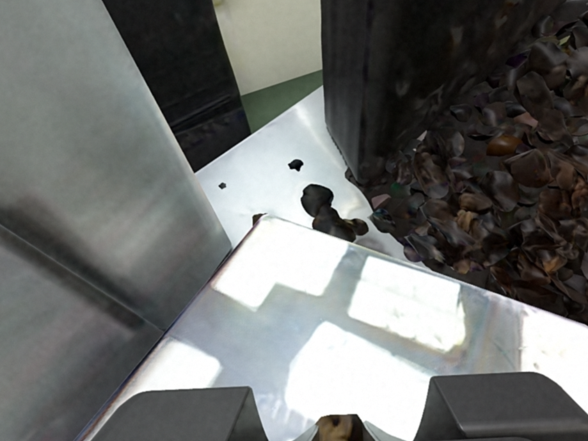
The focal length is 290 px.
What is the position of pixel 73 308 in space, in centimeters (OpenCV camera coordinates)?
(-14.6, 6.3, 22.1)

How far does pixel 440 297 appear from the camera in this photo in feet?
0.69

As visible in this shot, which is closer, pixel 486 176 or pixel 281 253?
pixel 281 253

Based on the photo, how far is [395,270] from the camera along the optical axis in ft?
0.76

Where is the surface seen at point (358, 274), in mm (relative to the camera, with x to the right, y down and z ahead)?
(58, 47, 233)

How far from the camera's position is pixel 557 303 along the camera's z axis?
0.23 meters

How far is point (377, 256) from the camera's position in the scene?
242 mm

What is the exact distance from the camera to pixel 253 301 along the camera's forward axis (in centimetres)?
23.2

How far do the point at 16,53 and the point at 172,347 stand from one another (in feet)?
0.62

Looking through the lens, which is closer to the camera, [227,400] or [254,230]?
[227,400]

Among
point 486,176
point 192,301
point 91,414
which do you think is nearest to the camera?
point 192,301

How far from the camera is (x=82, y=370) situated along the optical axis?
245 mm

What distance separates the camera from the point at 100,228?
0.787 feet

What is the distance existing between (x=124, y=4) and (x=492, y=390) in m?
1.28

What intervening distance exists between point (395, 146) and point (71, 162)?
1.153ft

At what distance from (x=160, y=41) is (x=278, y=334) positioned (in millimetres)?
1193

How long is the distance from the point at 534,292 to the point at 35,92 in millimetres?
404

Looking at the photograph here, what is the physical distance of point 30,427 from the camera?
0.23m

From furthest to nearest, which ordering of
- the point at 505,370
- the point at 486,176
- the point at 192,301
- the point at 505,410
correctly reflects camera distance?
1. the point at 486,176
2. the point at 192,301
3. the point at 505,370
4. the point at 505,410

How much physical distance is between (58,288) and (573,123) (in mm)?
542

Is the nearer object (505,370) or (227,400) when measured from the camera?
(227,400)

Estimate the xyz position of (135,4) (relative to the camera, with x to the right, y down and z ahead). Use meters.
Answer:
(-0.452, -0.643, 1.023)

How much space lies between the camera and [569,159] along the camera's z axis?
0.824 ft
